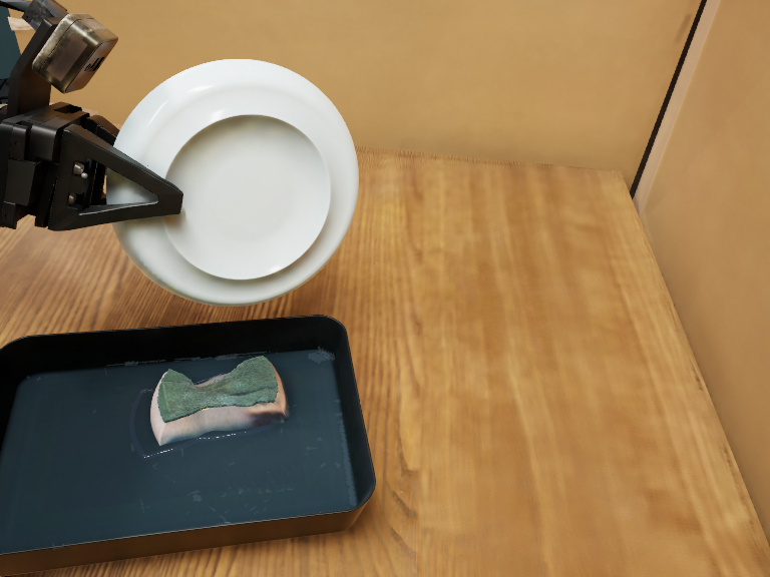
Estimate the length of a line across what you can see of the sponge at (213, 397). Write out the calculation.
Actual size ≈ 10.1 cm
Edge pixels: (150, 409), (283, 385)
Apparent size = √((283 - 150)² + (409 - 385)²) = 135 px
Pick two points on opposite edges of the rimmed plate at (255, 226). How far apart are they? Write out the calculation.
Actual size ≈ 17.5 cm
Edge pixels: (232, 306), (238, 59)
Apparent size = √((238 - 232)² + (306 - 59)²) = 247 px
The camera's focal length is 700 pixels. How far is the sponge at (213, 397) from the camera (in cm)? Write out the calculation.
Depth = focal length × actual size / apparent size = 700 × 10.1 / 135 = 52.4 cm
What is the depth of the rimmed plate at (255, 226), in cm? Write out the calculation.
Depth = focal length × actual size / apparent size = 700 × 17.5 / 247 = 49.6 cm
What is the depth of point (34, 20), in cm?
43.4
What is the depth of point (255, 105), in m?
0.468
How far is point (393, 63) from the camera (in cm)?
81.5
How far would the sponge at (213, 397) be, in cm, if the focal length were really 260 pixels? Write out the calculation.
Depth = focal length × actual size / apparent size = 260 × 10.1 / 135 = 19.5 cm
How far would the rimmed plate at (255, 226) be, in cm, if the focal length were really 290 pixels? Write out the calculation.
Depth = focal length × actual size / apparent size = 290 × 17.5 / 247 = 20.5 cm
